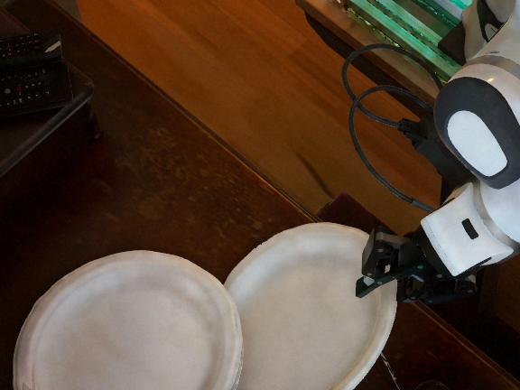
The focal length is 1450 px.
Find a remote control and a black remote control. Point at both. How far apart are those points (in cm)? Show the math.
Remote control: at (19, 89), depth ≈ 165.5 cm
Black remote control: at (32, 52), depth ≈ 165.5 cm
Offset in the image plane ≈ 4.5 cm
Depth offset = 165.5 − 165.5 = 0.0 cm
Straight-line distance = √(offset in the image plane² + depth offset²) = √(4.5² + 0.0²) = 4.5 cm
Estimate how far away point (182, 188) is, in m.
1.755
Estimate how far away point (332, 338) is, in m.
1.585
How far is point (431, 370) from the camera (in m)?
1.647
